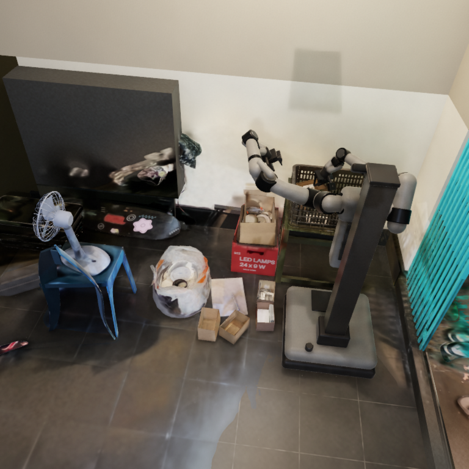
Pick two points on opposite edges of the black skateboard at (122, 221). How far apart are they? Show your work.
Actual size ≈ 21.8 cm
Edge pixels: (120, 235), (125, 204)
Size in the image = √((125 - 120)² + (235 - 204)²) = 31 px
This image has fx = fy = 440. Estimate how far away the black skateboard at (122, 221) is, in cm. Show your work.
Depth = focal length · actual size / size in the image = 440 · 21.8 / 31 = 309.4 cm
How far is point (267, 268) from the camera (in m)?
2.819
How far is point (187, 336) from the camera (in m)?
2.493
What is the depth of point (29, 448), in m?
2.008
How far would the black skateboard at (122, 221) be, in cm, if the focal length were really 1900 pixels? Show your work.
Depth = focal length · actual size / size in the image = 1900 · 21.8 / 31 = 1336.1 cm
